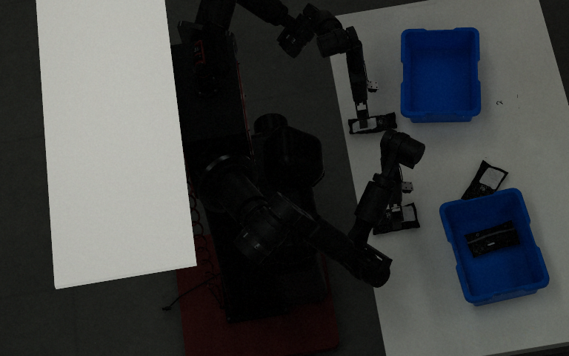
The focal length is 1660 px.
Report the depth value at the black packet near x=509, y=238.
14.9 ft
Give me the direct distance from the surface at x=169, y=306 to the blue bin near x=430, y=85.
3.5 ft
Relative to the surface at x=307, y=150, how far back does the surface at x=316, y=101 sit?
3.3 ft
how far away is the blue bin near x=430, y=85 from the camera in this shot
15.9 ft
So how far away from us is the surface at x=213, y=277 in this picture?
17.0 ft
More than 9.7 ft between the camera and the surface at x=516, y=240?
yes
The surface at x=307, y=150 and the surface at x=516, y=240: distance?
2.0 ft
